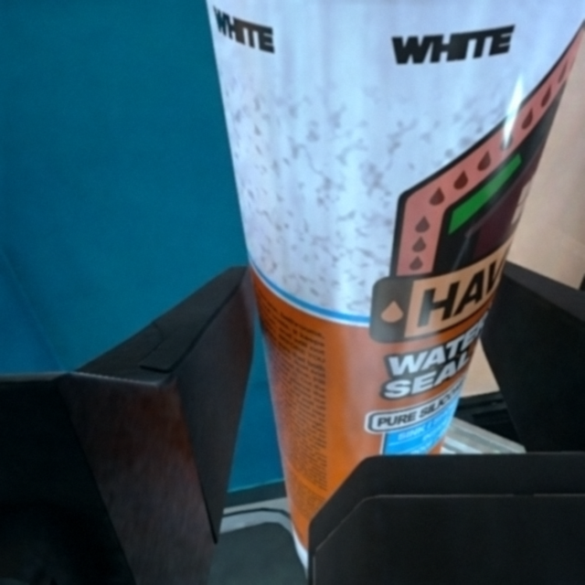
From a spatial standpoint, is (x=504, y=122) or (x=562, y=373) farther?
(x=562, y=373)

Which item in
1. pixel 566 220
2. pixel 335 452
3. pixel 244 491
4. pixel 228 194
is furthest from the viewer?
pixel 244 491

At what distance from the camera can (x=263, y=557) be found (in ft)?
2.896

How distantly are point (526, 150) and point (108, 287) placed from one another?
22.3 cm

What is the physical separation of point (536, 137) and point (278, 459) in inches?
9.27

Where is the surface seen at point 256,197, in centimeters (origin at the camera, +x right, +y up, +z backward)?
(-0.5, 1.4, -6.9)

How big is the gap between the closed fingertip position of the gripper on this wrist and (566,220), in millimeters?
222

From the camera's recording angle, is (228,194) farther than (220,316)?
Yes

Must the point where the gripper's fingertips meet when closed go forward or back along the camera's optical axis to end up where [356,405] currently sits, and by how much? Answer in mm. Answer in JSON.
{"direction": "back", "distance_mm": 20}

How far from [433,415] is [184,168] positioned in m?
0.163

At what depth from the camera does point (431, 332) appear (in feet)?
0.252

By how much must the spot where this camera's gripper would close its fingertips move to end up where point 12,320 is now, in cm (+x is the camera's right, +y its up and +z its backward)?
(-14.9, -1.7, -11.6)

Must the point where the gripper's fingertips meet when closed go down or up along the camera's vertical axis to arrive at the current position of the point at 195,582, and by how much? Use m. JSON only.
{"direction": "down", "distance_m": 0.047}

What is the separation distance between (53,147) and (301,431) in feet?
0.545

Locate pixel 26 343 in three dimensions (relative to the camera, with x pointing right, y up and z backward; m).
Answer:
(-0.132, -0.025, -0.237)

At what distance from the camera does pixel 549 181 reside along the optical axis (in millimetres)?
260

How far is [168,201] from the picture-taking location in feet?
0.736

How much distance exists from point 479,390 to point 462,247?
322 millimetres

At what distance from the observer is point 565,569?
0.019 metres

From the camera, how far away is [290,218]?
0.066 m

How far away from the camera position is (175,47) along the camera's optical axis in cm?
18.9

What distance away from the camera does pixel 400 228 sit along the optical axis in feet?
0.199

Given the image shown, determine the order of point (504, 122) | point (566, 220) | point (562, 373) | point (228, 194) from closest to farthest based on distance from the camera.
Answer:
point (504, 122), point (562, 373), point (228, 194), point (566, 220)

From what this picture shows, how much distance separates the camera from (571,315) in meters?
0.072

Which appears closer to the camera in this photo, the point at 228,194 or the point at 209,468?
the point at 209,468

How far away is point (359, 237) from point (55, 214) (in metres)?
0.197

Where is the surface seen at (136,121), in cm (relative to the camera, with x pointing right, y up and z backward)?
(-6.5, 7.2, -20.2)
